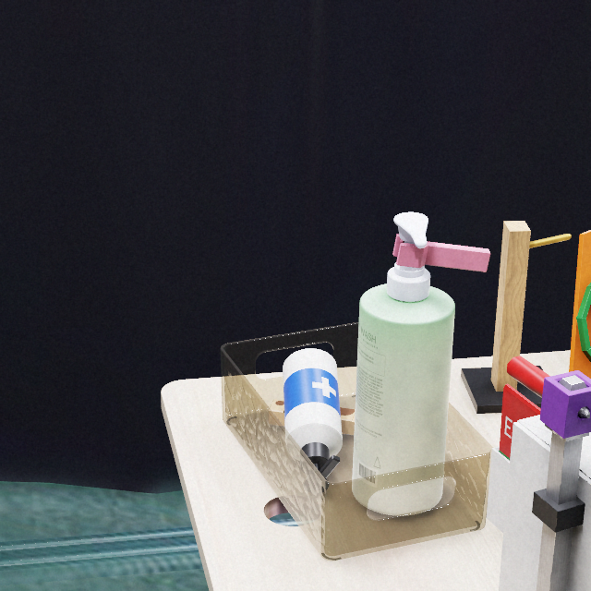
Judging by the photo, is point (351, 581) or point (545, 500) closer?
point (545, 500)

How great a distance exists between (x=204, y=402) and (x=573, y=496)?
594mm

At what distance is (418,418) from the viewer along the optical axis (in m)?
1.37

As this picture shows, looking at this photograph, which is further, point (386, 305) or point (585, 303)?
point (386, 305)

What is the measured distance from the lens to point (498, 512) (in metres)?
1.24

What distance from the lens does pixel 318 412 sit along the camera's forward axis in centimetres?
146.2

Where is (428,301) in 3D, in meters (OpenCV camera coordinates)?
(0.108, 0.005, 1.352)

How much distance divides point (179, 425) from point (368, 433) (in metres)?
0.23

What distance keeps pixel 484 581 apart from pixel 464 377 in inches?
12.96

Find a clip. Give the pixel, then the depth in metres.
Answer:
[448,259], 1.348 metres

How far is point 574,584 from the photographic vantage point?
1084 millimetres

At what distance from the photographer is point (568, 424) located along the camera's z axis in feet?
3.35

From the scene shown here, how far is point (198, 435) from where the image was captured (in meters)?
1.53

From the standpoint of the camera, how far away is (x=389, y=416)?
4.490ft

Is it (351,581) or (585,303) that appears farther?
(351,581)

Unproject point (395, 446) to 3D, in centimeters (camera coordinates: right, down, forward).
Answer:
(8.3, 12.5, 137.9)

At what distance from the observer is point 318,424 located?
145.2 centimetres

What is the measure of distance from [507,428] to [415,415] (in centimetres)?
16.6

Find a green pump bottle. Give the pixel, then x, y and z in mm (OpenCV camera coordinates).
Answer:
[416, 352], at (97, 46, 1341)
